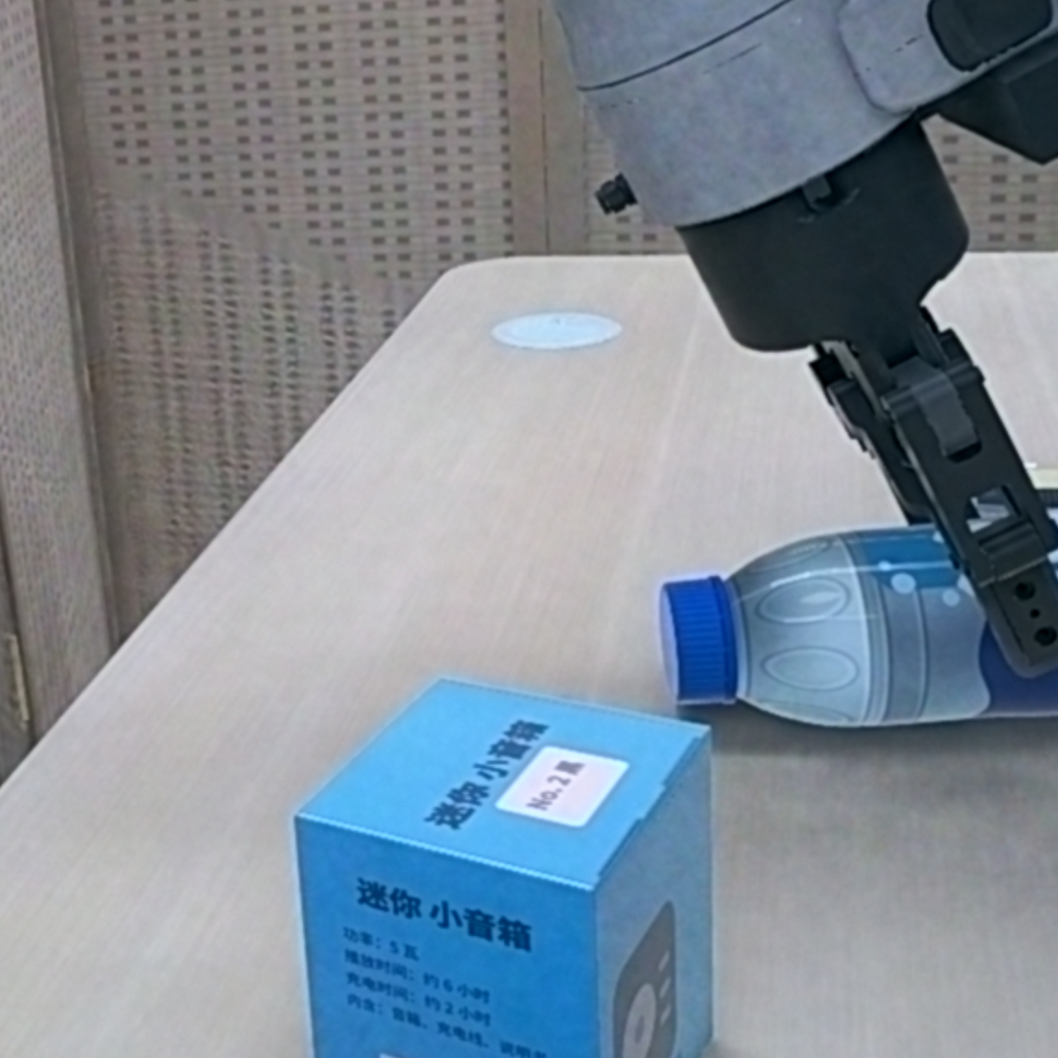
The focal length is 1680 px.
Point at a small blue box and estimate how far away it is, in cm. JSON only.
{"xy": [538, 1016], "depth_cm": 34.0}
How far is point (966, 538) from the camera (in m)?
0.452
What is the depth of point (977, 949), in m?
0.427
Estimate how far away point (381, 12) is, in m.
1.555
